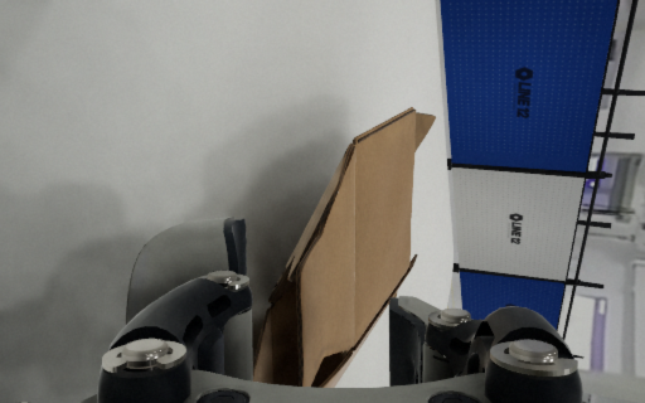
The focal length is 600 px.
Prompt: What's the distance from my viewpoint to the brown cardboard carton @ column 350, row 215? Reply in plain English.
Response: I'd estimate 19.8 cm.

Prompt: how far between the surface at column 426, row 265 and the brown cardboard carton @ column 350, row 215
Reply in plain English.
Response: ~43.0 cm

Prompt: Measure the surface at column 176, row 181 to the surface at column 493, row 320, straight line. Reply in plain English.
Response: It's about 11.1 cm.

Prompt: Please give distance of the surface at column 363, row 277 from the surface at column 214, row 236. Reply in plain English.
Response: I'd say 11.8 cm.

